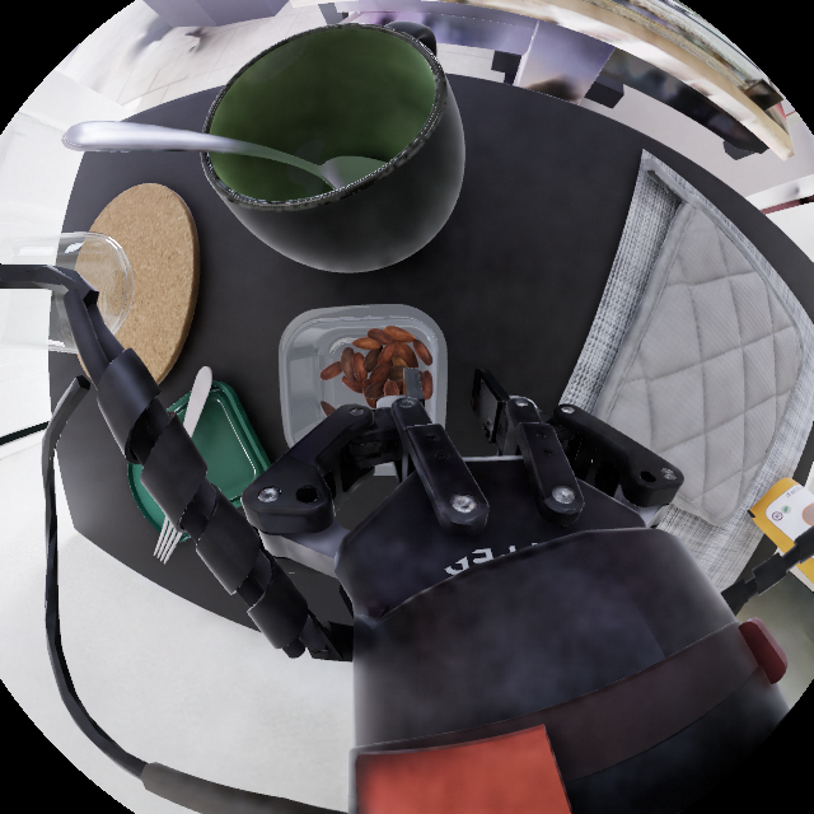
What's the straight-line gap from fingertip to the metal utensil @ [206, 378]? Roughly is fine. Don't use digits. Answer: Fifteen centimetres.
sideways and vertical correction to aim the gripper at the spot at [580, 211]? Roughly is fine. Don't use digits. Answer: Nine centimetres right / ten centimetres up.
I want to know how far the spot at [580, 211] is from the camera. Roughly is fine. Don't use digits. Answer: Seventeen centimetres.
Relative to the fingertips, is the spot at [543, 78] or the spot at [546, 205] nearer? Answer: The spot at [546, 205].
